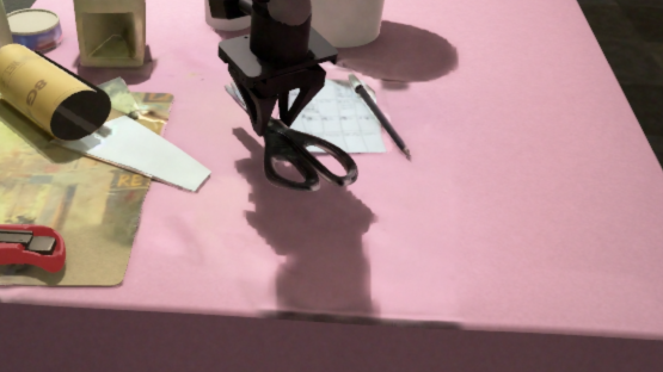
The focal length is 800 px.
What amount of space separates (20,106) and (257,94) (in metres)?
0.284

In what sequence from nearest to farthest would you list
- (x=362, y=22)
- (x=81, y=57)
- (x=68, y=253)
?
(x=68, y=253) < (x=81, y=57) < (x=362, y=22)

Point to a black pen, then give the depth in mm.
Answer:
(363, 92), 966 mm

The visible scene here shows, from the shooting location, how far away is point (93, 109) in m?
0.890

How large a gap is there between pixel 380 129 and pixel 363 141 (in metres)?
0.034

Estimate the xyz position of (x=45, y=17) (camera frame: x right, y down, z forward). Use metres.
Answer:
(-0.377, -0.223, 1.046)

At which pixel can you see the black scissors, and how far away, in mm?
[292, 140], 814 mm

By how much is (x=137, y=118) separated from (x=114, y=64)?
12.9 centimetres

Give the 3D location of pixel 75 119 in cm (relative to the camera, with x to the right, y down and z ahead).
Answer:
(-28.6, -7.4, 88.9)

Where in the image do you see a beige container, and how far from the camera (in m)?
(110, 41), 1.023 m

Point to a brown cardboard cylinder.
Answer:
[85,103]

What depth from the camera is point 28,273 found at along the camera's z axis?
0.698 m

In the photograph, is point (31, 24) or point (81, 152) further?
point (31, 24)

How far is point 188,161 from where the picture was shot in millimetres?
839

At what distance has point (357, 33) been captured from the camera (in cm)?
107.4

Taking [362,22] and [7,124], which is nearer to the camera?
[7,124]

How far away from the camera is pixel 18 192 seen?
0.785m

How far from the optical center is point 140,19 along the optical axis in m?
0.967

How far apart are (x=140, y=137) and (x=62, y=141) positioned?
0.083m

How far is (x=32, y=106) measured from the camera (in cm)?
83.8

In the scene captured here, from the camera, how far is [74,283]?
0.692m
